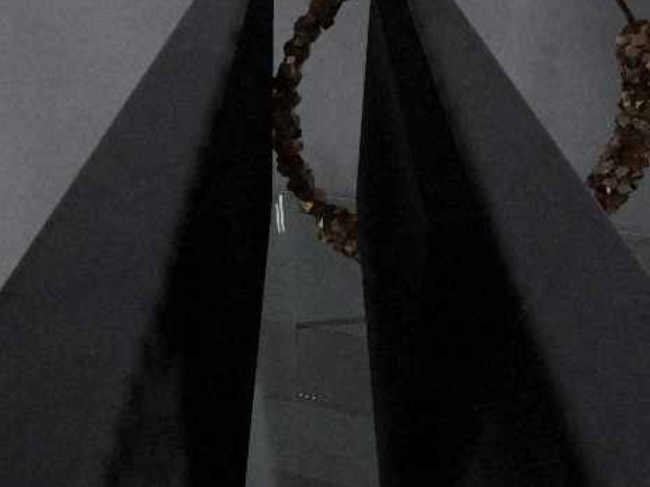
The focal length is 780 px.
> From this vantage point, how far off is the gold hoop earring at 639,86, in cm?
In this image, the depth of the gold hoop earring at 639,86 is roughly 8.6 centimeters.
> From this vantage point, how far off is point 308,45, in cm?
In this image, the depth of point 308,45 is roughly 8.4 centimeters.
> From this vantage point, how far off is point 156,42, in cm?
In this image, the depth of point 156,42 is roughly 16.9 centimeters.
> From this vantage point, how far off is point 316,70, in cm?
In this image, the depth of point 316,70 is roughly 15.8 centimeters.
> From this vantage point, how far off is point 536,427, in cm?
In this image, the depth of point 536,427 is roughly 3.2 centimeters.
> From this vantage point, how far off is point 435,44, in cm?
In this image, the depth of point 435,44 is roughly 6.4 centimeters.
